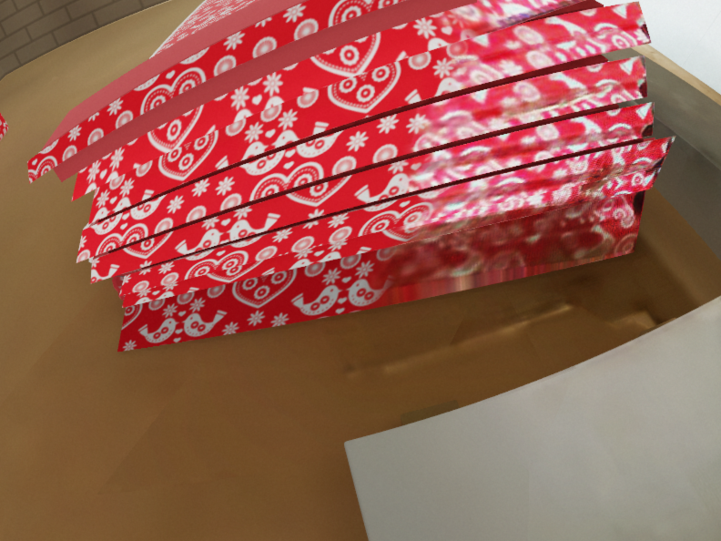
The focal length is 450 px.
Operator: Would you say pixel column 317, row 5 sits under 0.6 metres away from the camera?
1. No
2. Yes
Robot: 2
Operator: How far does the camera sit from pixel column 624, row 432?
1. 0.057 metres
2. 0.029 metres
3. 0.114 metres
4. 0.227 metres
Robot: 4
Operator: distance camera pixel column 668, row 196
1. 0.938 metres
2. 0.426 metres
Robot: 2
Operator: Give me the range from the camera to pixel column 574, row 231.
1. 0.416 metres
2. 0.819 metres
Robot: 1
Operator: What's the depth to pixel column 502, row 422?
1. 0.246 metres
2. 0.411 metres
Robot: 1
